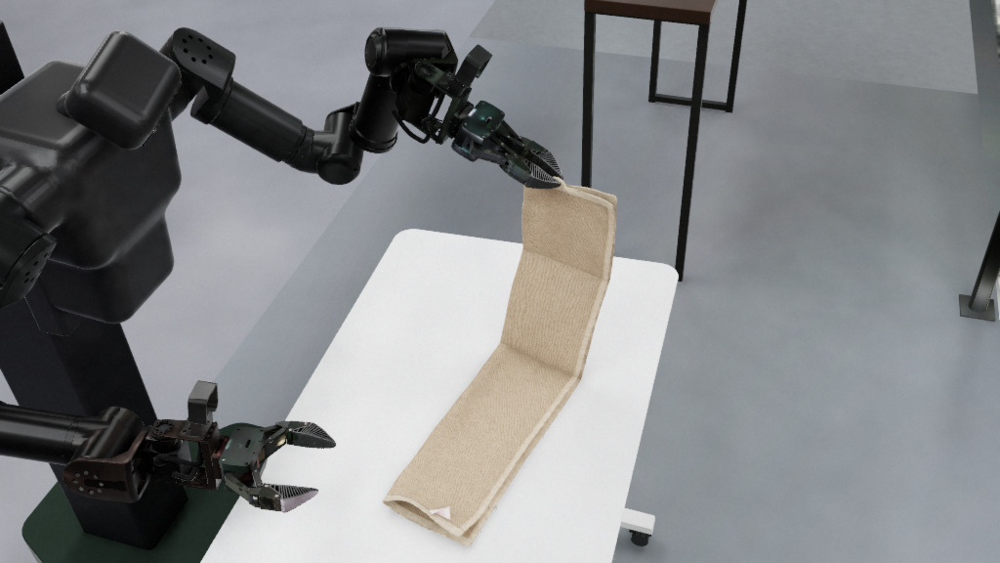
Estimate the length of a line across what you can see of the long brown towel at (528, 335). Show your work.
Physical size ≈ 57.5 cm
Edge pixels: (439, 533), (594, 189)
Apparent size = √((594 - 439)² + (533 - 189)²) = 377 px
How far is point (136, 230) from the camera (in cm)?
152.4
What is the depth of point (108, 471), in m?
1.392
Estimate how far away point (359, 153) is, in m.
1.748
